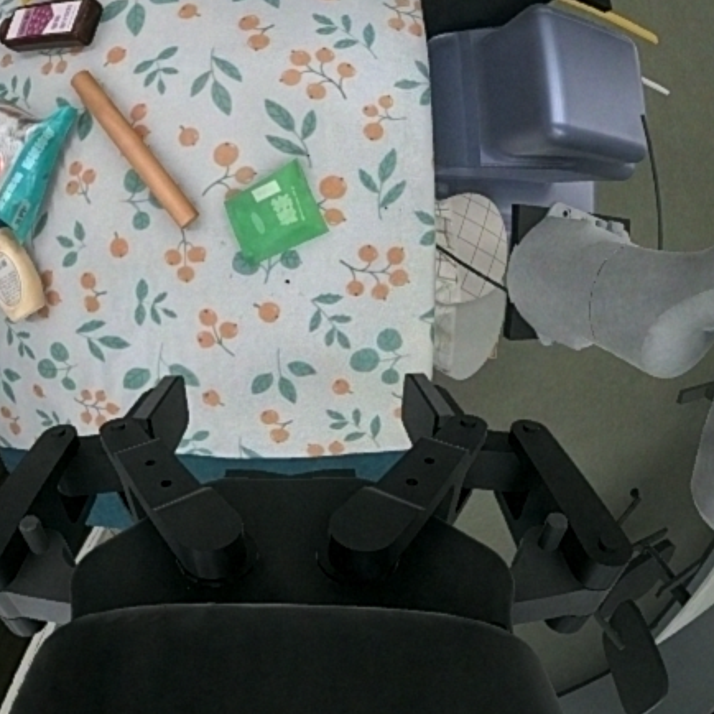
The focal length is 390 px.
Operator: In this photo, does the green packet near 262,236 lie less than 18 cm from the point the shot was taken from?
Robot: no
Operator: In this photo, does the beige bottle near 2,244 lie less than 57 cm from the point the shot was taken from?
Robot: yes
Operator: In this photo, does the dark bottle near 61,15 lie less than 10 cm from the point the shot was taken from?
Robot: no
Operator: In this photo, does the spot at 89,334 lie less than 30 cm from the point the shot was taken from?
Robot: no
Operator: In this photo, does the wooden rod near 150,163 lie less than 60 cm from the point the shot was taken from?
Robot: yes
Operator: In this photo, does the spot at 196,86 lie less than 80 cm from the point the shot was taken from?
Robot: yes
